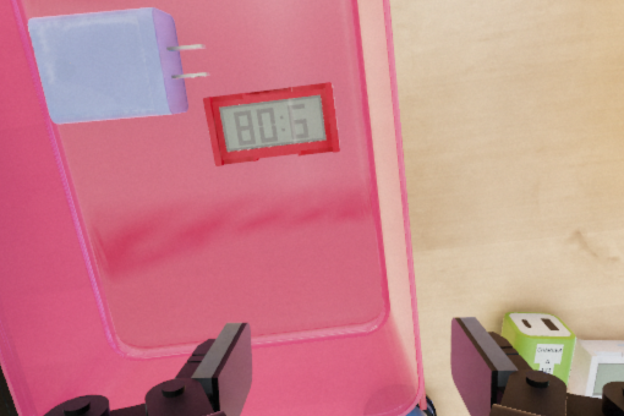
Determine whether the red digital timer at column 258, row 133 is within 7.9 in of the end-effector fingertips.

Yes

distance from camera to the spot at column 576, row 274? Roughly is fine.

10 in

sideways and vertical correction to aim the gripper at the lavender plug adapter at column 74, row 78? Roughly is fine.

5 in to the left and 4 in up

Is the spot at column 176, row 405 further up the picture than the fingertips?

No

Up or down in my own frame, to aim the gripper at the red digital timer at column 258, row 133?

Up

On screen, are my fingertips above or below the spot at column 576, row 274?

Below

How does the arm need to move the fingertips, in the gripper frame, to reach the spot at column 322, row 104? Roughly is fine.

0 in to the left, 3 in up and 3 in forward

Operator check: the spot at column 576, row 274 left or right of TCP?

Right

